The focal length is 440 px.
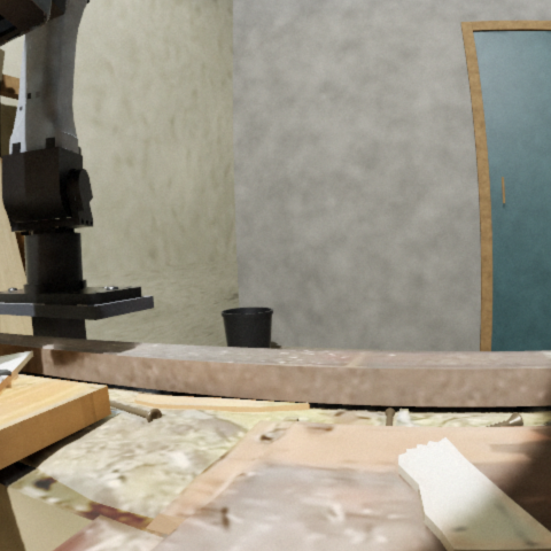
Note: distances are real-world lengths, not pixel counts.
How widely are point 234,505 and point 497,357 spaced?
0.111 m

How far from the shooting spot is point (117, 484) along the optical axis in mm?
99

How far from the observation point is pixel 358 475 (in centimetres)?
9.3

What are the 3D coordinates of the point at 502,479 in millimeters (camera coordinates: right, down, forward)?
(50, 45, 82)

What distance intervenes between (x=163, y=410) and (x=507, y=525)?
12.3 centimetres

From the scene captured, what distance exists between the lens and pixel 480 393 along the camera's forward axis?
13.4 centimetres

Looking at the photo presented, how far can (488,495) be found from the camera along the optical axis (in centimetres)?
7.3

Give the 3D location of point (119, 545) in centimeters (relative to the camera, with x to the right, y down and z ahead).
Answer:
(-3.3, 5.5, 7.6)

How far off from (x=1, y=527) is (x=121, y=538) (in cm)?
5.7

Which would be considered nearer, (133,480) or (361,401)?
(133,480)

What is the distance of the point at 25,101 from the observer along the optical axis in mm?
370

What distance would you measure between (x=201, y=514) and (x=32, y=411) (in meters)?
0.067

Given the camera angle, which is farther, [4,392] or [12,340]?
[12,340]

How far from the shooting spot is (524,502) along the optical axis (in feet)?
0.235

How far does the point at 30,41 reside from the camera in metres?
0.363

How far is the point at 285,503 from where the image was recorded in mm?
83

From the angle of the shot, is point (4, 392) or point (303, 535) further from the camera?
point (4, 392)
